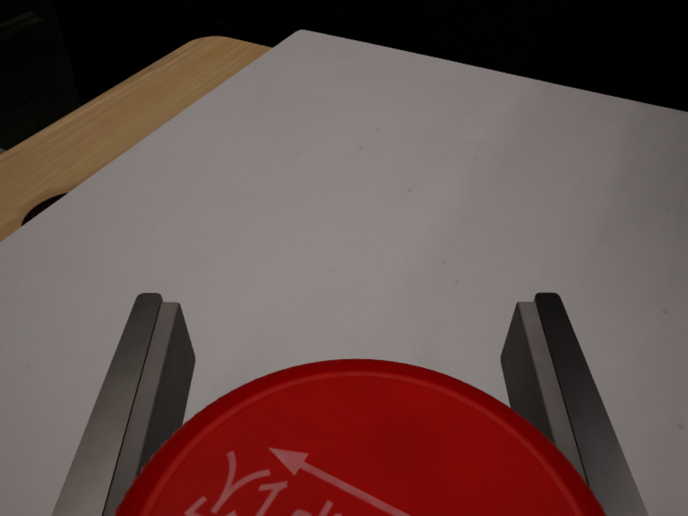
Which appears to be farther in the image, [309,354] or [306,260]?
[306,260]

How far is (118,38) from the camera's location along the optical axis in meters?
1.334

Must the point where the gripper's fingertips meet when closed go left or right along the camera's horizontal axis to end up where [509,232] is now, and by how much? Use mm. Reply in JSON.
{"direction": "right", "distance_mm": 84}

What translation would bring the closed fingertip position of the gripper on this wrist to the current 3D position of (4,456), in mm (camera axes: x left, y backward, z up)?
(125, -113, -59)

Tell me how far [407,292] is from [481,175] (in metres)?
0.105

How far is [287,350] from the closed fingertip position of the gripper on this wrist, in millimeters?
153

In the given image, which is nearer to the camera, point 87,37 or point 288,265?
point 288,265

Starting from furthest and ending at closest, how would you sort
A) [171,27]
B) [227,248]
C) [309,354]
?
1. [171,27]
2. [227,248]
3. [309,354]

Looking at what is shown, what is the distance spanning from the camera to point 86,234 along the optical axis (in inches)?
12.56

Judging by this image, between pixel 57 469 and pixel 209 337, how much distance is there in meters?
0.076

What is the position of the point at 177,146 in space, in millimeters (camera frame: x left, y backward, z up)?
(102, -379, 68)

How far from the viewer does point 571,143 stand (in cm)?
37.9

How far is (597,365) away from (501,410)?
0.785 ft

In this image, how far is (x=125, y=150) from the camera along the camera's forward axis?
413mm

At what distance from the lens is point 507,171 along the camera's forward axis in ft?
1.174

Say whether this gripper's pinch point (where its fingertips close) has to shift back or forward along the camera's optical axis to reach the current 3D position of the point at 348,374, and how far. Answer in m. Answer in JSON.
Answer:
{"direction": "back", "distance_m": 0.073}

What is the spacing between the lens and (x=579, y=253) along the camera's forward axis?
0.307 metres

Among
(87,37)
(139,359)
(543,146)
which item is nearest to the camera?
(139,359)

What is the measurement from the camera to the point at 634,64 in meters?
1.234

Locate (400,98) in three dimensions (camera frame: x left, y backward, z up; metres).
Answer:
(-0.039, -0.421, 0.108)

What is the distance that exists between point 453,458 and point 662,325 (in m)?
0.271

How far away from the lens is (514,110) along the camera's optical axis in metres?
0.409

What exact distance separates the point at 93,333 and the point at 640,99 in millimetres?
1333

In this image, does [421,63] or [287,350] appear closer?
[287,350]

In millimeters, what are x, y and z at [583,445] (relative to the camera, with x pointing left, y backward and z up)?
(-34, -88, -27)

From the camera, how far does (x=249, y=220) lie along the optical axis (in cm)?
32.6

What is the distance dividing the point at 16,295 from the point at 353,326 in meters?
0.157
